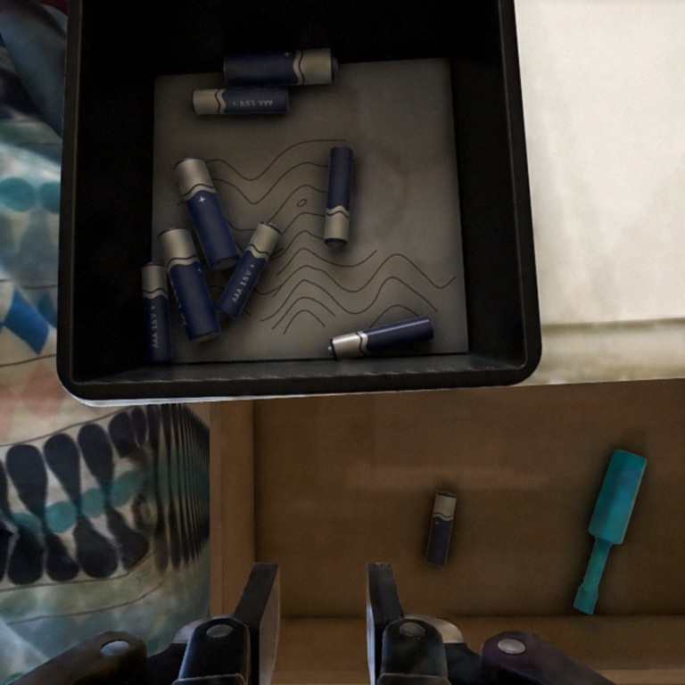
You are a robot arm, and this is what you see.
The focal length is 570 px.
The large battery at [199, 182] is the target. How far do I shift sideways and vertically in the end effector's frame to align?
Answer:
left: 56mm; up: 140mm
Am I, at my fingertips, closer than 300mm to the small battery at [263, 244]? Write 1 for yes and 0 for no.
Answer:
1
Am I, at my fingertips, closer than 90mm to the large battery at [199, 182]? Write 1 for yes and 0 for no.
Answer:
0
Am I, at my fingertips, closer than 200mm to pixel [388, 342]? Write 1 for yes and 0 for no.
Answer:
1
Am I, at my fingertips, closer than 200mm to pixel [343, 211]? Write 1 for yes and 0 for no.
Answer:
1
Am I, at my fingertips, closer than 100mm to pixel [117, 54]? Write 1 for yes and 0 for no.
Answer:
0
